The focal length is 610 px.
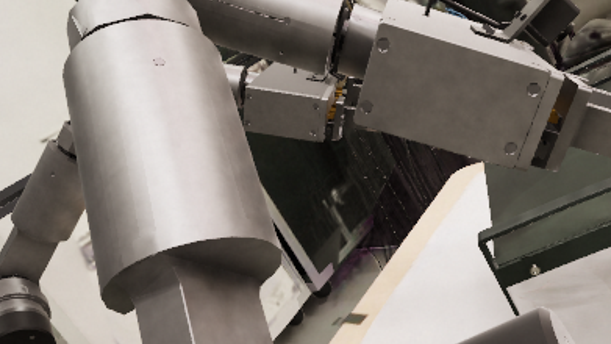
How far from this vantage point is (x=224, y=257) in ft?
0.655

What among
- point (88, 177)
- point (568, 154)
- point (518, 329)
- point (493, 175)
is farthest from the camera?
point (493, 175)

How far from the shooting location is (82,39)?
23.8cm

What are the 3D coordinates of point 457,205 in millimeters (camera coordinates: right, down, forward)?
(249, 55, 977)

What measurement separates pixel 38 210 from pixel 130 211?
1.636 feet

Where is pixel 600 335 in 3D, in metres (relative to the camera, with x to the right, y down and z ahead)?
(0.275, 0.152, 0.531)

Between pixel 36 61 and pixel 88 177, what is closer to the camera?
pixel 88 177

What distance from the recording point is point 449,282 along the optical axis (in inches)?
30.36

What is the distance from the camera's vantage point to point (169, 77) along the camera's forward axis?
0.216 meters

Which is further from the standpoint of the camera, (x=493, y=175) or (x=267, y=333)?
(x=493, y=175)

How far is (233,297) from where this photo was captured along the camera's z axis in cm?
20.4

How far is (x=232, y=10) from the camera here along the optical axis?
305 millimetres

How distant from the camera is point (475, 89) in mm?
241

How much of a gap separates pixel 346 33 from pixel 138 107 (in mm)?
130

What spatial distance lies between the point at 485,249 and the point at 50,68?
1.817 m

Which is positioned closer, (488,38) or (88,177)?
(88,177)

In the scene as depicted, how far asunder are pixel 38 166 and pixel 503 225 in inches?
18.30

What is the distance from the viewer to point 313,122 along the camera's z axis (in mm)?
579

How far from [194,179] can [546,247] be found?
1.057 ft

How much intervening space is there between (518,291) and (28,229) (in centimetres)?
52.5

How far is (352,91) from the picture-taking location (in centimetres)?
69.4

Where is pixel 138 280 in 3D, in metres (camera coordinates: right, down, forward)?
(-0.050, 0.033, 0.189)

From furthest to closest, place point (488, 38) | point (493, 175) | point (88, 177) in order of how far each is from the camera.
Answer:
point (493, 175) → point (488, 38) → point (88, 177)
